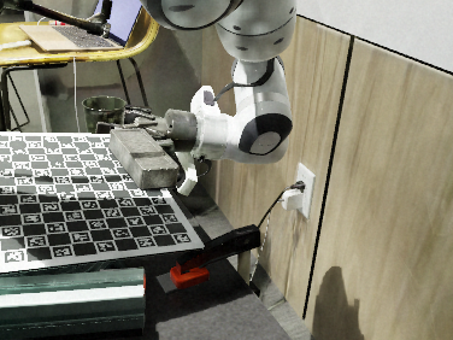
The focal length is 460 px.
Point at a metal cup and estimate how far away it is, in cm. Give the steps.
Position in the image: (112, 113)
Endpoints: (84, 116), (125, 109)
Size in pixels = sqrt((125 - 84)^2 + (116 - 109)^2) = 42 px
Actual size: about 6.6 cm
Distance = focal length * actual size / size in pixels = 460 * 6.6 / 42 = 72.3 cm
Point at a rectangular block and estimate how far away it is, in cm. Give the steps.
Position in the image: (152, 157)
Endpoints: (126, 173), (159, 144)
Size in pixels = sqrt((159 - 126)^2 + (173 - 144)^2) = 44 px
Actual size: about 6.0 cm
Distance = focal length * actual size / size in pixels = 460 * 6.0 / 44 = 62.7 cm
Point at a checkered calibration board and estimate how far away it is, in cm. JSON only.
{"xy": [84, 216], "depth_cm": 48.7}
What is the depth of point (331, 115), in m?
1.145
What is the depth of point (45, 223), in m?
0.461
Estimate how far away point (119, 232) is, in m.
0.475
